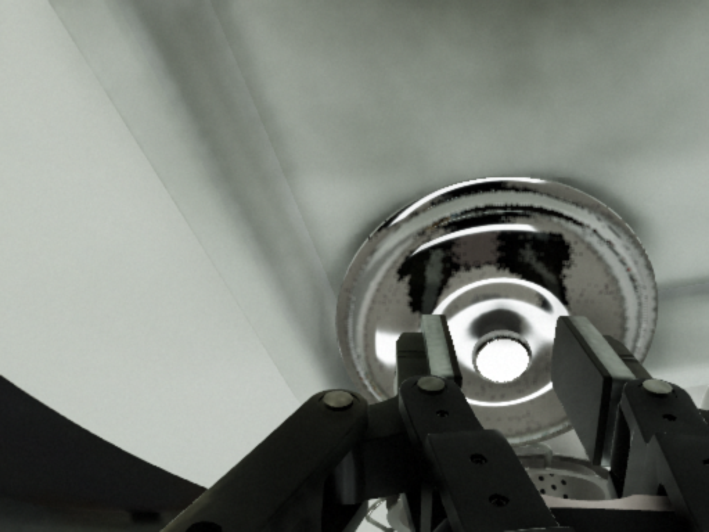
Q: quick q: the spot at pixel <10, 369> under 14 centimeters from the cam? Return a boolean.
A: False
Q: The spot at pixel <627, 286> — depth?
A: 17.1 centimeters.
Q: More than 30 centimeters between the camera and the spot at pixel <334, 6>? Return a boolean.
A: False
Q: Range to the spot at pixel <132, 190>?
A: 17.0 centimeters.
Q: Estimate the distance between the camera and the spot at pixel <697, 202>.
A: 17.7 centimeters.
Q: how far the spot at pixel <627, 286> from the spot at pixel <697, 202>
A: 3.4 centimeters.
